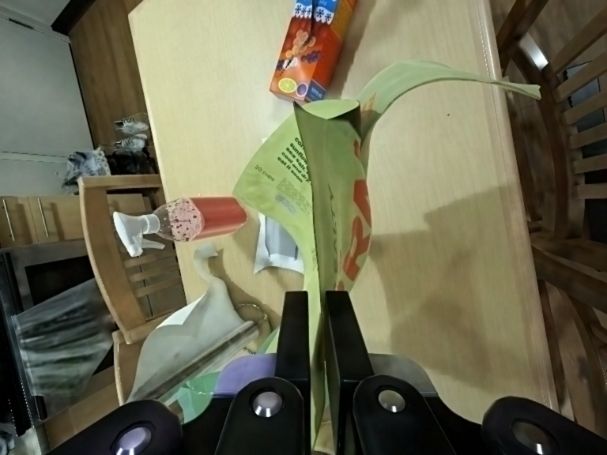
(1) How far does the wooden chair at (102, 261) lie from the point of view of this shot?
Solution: Close to 761 millimeters.
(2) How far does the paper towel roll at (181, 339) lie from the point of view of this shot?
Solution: Close to 512 millimeters.
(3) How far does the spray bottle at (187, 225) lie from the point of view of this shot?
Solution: Close to 495 millimeters.
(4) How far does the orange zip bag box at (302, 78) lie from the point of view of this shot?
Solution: Close to 466 millimeters.
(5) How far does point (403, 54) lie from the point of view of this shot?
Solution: Close to 442 millimeters.
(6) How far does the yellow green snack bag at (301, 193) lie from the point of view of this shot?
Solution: Close to 295 millimeters.
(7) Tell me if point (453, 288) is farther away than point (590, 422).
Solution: No.
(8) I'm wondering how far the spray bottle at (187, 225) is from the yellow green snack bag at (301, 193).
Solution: It comes to 285 millimeters.
